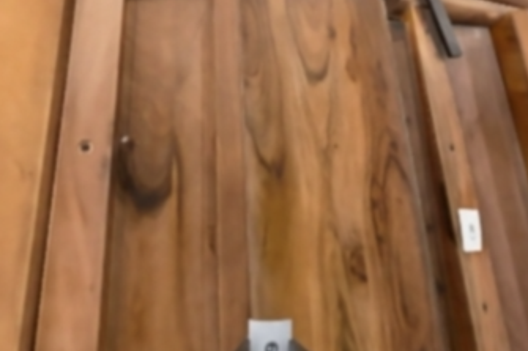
The lateral offset of the white code label near (472, 238) from the gripper fingertips is 215 millimeters to the right.
Ignoring sideways offset, the white code label near (472, 238) is ahead of the fingertips along the gripper's pointing direction by 136 millimeters.
